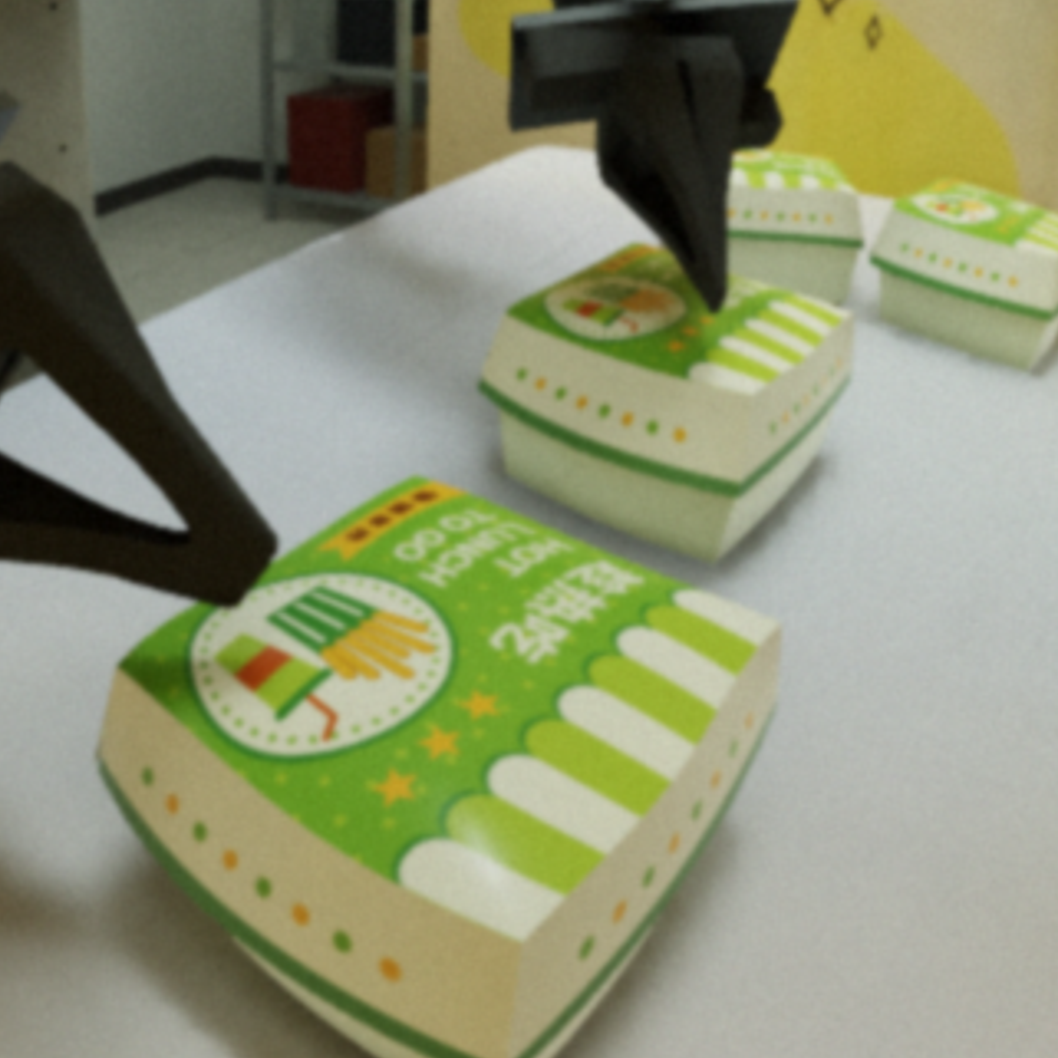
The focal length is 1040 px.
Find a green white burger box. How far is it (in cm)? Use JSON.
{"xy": [723, 426], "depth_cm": 32.9}
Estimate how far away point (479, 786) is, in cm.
16.8
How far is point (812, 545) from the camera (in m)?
0.364
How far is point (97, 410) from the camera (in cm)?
16.2
